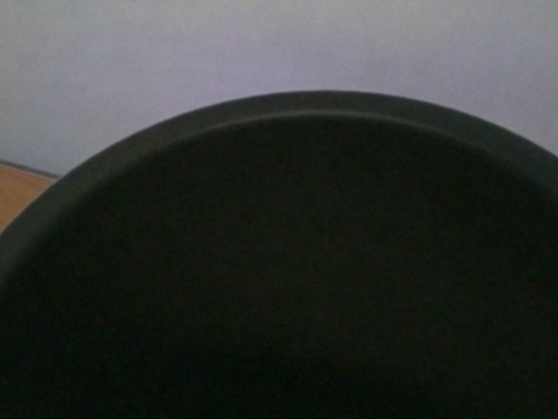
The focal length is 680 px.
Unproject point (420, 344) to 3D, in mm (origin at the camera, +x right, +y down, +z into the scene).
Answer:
(23, 22, 114)

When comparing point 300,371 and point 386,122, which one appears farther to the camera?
point 300,371

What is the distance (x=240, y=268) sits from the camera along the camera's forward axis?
109 mm

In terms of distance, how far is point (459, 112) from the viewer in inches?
3.28

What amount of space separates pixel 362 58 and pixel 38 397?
0.812ft

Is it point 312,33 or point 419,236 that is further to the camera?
point 312,33

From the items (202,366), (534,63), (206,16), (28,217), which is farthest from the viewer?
(206,16)

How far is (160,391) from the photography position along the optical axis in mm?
121

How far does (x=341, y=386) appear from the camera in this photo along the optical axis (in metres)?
0.134

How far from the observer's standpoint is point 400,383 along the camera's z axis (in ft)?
0.411

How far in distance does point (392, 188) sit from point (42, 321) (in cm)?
4.9

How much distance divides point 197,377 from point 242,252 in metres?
0.032

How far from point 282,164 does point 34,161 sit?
404mm

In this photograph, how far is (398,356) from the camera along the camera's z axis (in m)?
0.120

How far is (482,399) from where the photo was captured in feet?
0.359

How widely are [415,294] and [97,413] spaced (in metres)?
0.053

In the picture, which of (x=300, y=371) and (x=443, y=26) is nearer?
(x=300, y=371)

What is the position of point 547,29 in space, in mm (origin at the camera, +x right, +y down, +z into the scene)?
(107, -71, 268)

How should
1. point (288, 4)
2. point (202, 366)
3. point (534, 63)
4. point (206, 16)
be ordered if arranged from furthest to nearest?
point (206, 16)
point (288, 4)
point (534, 63)
point (202, 366)

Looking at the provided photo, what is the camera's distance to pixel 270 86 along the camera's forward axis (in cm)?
34.0

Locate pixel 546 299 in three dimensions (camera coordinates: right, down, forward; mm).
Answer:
(32, 11, 84)

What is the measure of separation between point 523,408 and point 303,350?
41 mm

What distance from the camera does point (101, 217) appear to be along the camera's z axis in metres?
0.088
